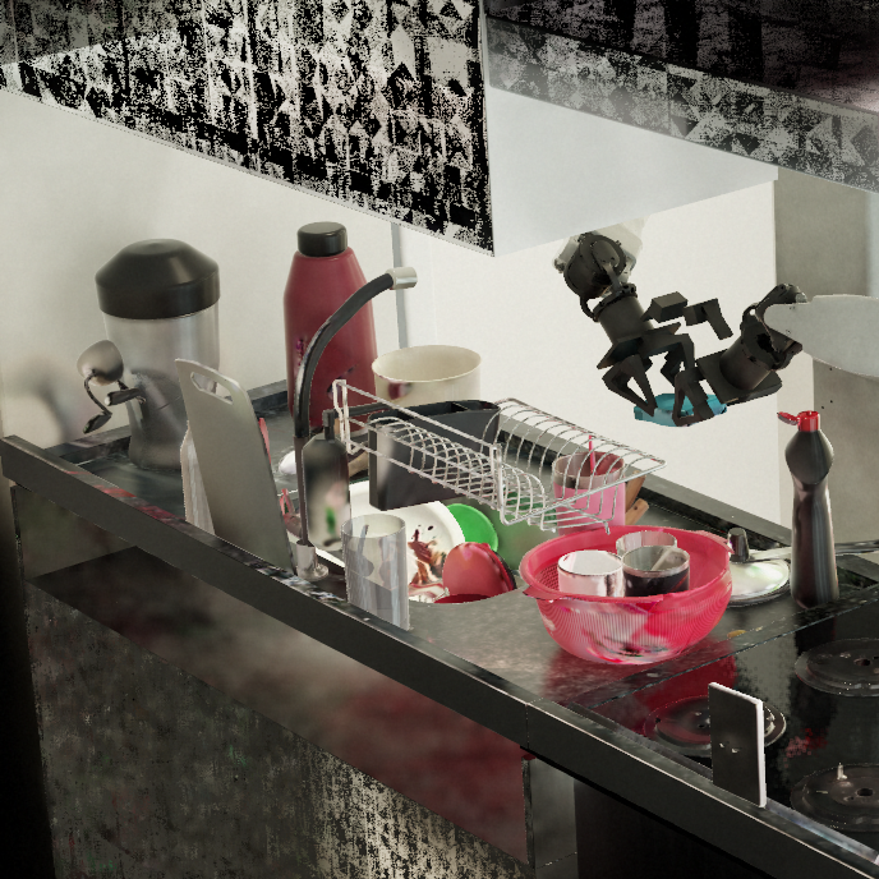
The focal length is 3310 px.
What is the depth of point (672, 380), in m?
4.224
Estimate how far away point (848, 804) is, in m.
3.541
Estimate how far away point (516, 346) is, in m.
6.072
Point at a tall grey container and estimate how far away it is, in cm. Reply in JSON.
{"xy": [153, 447], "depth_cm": 467.3}
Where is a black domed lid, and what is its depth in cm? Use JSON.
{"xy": [132, 294], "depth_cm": 456.2}
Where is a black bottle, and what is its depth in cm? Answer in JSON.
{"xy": [820, 558], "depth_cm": 407.1}
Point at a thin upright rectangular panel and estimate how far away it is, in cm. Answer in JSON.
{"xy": [735, 717], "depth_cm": 343.9}
